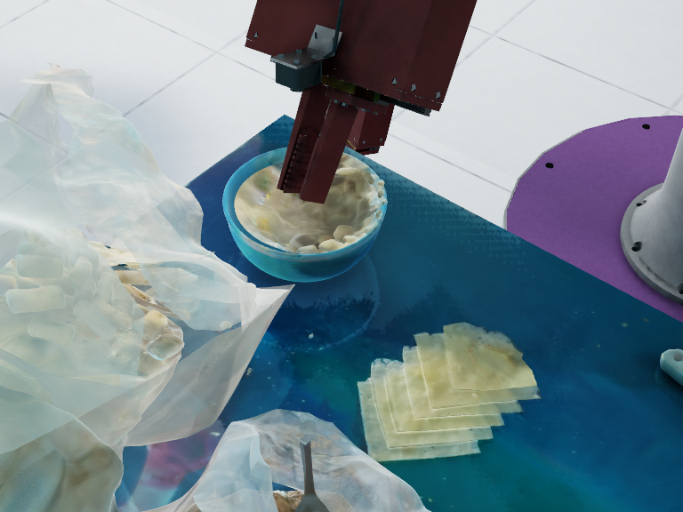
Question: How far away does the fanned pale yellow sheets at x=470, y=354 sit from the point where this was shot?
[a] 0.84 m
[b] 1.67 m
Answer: [a] 0.84 m

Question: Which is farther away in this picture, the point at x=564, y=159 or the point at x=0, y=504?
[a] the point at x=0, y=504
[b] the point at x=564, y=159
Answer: [b] the point at x=564, y=159

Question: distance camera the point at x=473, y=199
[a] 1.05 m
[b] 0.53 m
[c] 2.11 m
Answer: [c] 2.11 m

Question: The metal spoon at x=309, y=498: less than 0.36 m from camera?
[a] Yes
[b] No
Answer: [b] No

